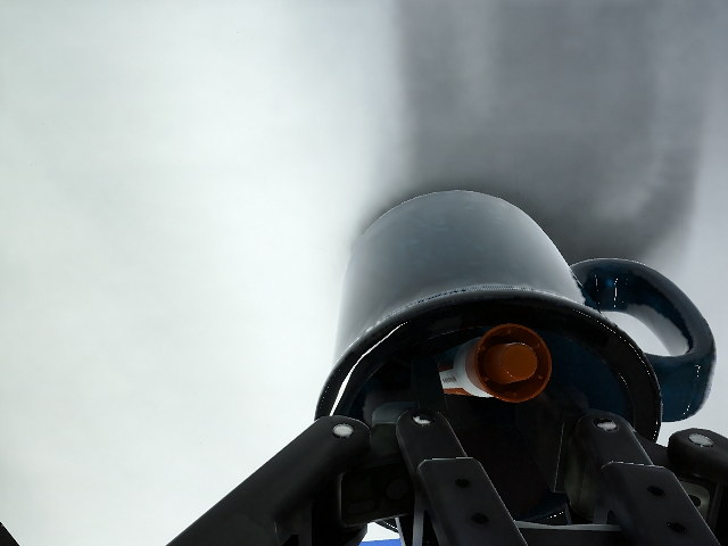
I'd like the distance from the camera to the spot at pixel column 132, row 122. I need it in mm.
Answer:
204 mm
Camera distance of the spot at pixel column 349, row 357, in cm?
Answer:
14.3 cm
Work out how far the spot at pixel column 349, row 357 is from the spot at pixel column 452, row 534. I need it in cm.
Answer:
6.8 cm
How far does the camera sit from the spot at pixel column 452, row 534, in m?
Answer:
0.080 m
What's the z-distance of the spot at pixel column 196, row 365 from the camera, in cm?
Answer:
26.4 cm
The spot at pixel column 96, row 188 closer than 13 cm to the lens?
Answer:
no
